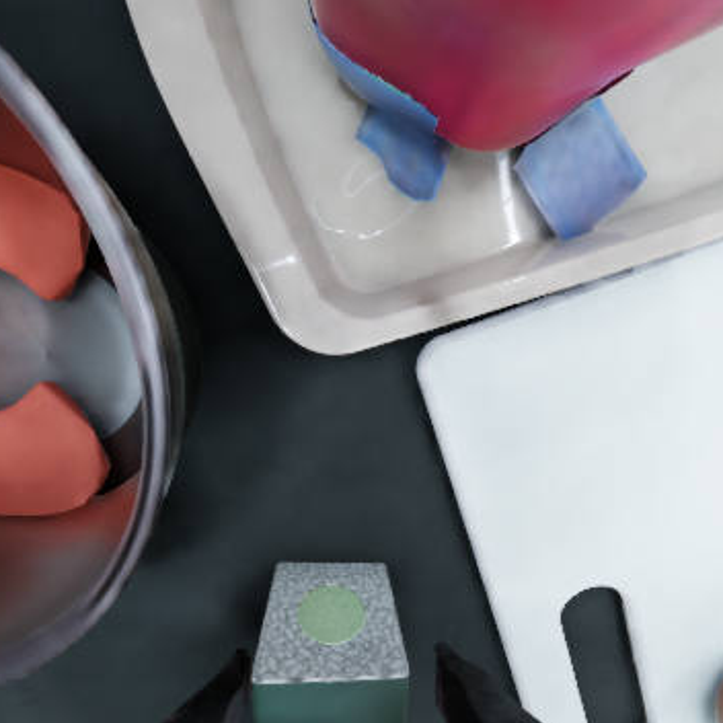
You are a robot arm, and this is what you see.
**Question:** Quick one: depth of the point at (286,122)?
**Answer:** approximately 84 millimetres

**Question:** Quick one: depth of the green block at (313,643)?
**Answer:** approximately 69 millimetres

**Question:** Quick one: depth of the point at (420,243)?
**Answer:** approximately 90 millimetres

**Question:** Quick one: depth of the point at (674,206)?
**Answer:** approximately 92 millimetres

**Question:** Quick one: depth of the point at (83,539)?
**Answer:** approximately 65 millimetres

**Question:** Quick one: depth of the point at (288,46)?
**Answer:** approximately 83 millimetres

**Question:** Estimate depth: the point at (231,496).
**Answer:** approximately 93 millimetres

